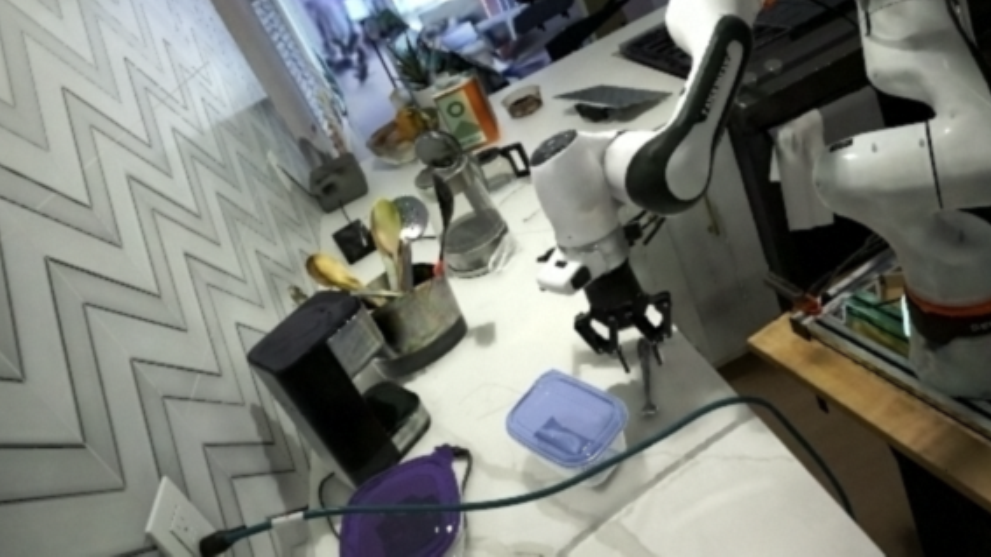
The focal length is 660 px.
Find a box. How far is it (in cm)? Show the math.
Location: (466, 116)
Edge pixels: (451, 77), (481, 146)
Size in the image = sqrt((481 - 451)^2 + (146 - 77)^2) = 75 px
True size ≈ 24.1 cm
Depth = focal length * true size / size in the image = 660 * 24.1 / 75 = 212.1 cm
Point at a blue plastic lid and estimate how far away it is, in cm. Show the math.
Location: (555, 403)
Edge pixels: (542, 457), (590, 385)
Size in the image = sqrt((590 - 542)^2 + (457 - 385)^2) = 87 px
True size ≈ 11.7 cm
Depth = focal length * true size / size in the image = 660 * 11.7 / 87 = 88.8 cm
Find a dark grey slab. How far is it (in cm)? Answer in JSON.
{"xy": [599, 109], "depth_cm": 176.5}
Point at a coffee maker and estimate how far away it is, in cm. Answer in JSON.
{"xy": [305, 365], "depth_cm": 91.2}
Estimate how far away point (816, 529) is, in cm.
67.3
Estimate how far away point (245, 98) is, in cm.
195.9
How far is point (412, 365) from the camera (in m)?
1.192
